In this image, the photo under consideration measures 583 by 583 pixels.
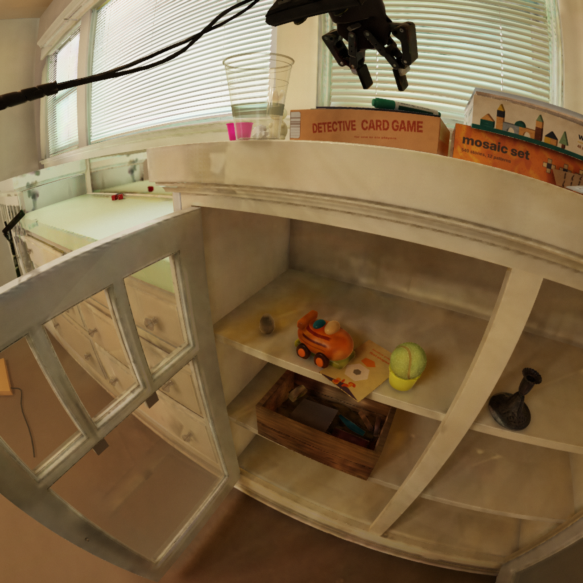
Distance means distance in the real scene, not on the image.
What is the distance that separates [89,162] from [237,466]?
166.4 cm

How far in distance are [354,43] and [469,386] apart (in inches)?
19.91

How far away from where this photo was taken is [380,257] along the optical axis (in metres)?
0.771

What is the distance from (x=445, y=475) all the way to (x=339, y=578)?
0.501 metres

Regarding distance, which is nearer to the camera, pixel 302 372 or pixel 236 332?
pixel 302 372

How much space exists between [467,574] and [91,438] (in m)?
1.167

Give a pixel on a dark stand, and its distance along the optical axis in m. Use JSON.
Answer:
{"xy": [505, 405], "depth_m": 0.412}

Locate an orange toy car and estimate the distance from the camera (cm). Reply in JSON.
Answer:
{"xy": [317, 336], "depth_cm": 54.2}

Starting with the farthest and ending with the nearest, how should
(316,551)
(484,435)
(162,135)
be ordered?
(162,135)
(316,551)
(484,435)

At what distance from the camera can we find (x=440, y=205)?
0.273 m

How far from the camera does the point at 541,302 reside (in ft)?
1.923

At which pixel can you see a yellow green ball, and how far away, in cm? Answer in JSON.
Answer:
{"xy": [406, 364], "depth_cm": 44.9}

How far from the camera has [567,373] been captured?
0.477 metres

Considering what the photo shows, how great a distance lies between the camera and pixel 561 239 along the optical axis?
21.6 centimetres

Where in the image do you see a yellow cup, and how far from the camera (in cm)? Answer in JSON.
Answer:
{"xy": [395, 382], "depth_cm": 47.8}

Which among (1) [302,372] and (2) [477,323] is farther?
(2) [477,323]

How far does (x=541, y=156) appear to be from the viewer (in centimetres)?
28.6

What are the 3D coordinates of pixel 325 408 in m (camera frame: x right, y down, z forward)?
(0.080, 0.275, 0.666)

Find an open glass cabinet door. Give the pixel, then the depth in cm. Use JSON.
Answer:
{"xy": [95, 393], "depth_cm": 34.8}

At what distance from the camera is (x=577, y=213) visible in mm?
197

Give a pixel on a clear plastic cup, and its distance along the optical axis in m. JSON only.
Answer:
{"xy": [251, 85], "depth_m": 0.282}

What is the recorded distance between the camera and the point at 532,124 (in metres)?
0.269

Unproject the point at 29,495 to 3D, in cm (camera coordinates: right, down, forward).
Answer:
(-35.4, 27.7, 22.5)
